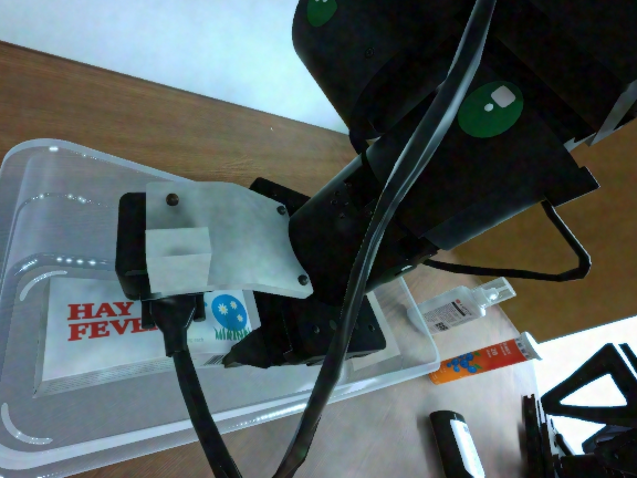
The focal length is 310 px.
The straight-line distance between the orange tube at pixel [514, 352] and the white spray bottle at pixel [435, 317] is 112 mm.
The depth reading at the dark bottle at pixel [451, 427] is 388 mm.
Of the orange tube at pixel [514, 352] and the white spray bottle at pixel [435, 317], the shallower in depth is the orange tube.
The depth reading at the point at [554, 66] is 109 mm.
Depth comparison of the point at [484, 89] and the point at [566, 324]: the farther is the point at [566, 324].
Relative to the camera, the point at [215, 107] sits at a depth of 443 mm.
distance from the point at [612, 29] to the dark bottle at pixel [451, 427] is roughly 417 mm
